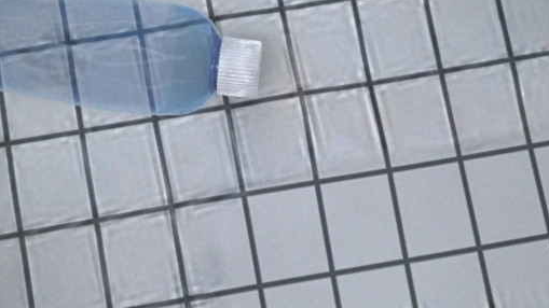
[INFO] nearer of pixel (370, 8) and the clear blue plastic bottle at (88, 45): The clear blue plastic bottle at (88, 45)
[INFO] range to pixel (139, 189): 16 inches
[INFO] the clear blue plastic bottle at (88, 45) distance from pixel (402, 13): 7 inches
[INFO] straight-line distance pixel (532, 142) to pixel (370, 8): 4 inches
[INFO] depth of pixel (532, 142): 16 inches
